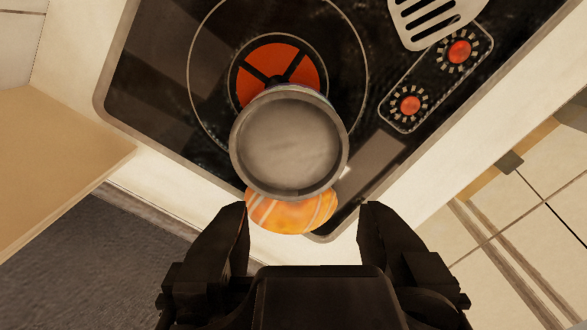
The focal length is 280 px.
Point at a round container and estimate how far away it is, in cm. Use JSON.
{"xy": [299, 140], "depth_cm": 15.6}
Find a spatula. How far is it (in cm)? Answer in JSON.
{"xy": [462, 8], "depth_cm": 13.4}
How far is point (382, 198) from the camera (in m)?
0.205
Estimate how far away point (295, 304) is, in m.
0.052
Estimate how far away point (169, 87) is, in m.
0.168
